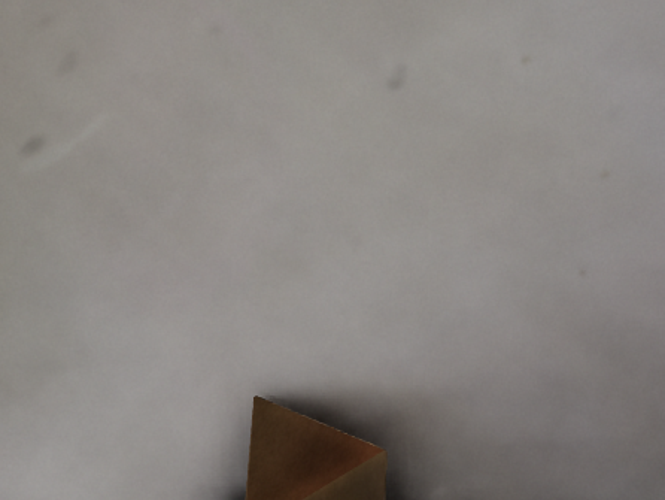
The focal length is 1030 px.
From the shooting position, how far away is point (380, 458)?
0.15 m

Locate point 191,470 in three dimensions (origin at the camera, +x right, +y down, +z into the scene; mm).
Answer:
(-24, 37, 173)

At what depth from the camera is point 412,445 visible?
0.566ft

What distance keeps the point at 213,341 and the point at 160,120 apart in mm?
37

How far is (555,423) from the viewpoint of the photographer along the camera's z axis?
0.564 ft

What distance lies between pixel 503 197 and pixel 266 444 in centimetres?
5.4

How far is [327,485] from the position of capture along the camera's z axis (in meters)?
0.15

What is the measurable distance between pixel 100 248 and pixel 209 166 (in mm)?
22

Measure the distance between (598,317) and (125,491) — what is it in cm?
8.4

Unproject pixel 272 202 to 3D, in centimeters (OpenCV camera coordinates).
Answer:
(-1.0, -0.8, 16.5)

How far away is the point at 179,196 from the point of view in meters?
0.17

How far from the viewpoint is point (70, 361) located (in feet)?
0.56

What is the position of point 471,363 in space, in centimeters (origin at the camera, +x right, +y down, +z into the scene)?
(2.3, 1.9, 17.0)

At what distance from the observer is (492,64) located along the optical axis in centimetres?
16.1

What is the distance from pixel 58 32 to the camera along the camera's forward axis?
0.524 feet

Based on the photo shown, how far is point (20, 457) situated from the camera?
0.566 ft

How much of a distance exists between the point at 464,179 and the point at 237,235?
3.8 centimetres
